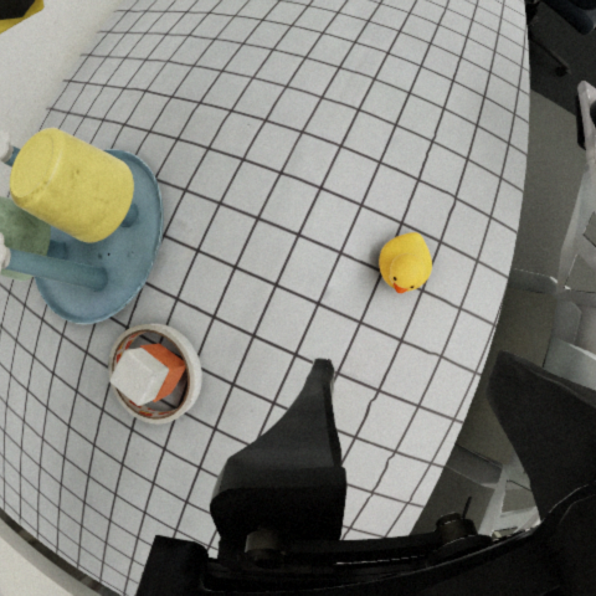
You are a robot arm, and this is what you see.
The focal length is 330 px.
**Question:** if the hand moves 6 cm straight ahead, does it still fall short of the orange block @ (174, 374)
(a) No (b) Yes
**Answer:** (b) Yes

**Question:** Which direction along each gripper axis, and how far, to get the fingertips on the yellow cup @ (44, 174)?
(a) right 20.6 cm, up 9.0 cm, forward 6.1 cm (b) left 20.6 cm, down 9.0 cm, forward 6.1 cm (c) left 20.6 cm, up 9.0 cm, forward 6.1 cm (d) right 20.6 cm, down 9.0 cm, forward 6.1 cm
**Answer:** (c) left 20.6 cm, up 9.0 cm, forward 6.1 cm

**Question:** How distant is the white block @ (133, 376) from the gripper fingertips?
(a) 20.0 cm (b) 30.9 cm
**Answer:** (a) 20.0 cm

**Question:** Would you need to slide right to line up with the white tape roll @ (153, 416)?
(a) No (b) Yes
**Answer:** (a) No

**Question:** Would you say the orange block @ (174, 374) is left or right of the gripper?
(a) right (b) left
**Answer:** (b) left

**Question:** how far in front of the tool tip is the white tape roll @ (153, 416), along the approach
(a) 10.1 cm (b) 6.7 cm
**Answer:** (a) 10.1 cm

